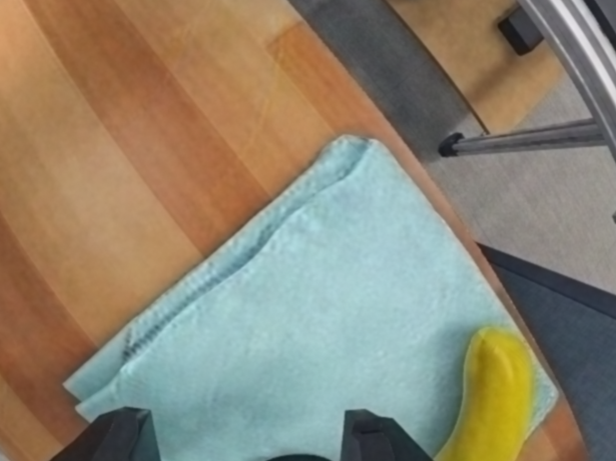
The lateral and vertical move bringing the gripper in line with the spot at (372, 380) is 4.0 cm right and 0.3 cm up.
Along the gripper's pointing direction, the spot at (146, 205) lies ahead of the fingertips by 4.3 cm.
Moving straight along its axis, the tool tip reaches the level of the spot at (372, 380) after 3.1 cm.
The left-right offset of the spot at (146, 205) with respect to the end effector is 3.7 cm left.
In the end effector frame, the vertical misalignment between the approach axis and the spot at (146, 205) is 6.2 cm up.
